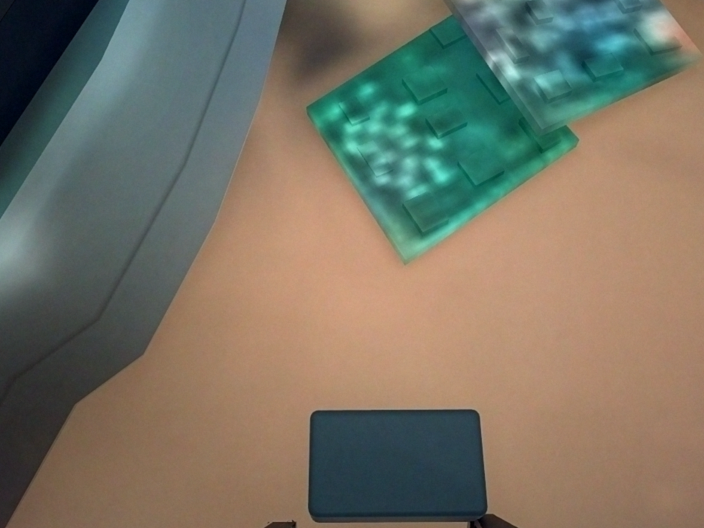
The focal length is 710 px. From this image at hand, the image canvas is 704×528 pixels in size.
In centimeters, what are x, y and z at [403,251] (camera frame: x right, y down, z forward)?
(0.9, -0.2, 12.8)

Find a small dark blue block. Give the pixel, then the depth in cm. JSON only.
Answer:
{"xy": [379, 485], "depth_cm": 8.0}

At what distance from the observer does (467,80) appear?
14.4cm

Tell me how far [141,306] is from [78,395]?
0.059 feet

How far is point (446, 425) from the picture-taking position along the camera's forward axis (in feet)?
0.27

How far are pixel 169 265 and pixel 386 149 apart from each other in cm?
4.7

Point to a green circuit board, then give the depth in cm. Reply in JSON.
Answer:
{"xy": [437, 97], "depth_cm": 14.2}

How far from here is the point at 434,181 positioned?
5.28 inches

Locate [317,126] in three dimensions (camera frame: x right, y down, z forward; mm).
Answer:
(-7, -27, 141)

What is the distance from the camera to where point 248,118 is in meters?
0.14

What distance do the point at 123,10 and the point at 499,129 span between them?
0.07 meters

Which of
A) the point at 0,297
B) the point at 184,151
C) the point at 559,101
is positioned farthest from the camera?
the point at 559,101

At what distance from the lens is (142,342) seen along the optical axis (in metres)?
0.12

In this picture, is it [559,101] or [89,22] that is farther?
[559,101]

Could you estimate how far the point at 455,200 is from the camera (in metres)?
0.13

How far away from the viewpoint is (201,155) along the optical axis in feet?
0.38

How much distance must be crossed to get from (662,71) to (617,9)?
1.8 centimetres

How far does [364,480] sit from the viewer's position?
80mm

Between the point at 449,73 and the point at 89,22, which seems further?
the point at 449,73
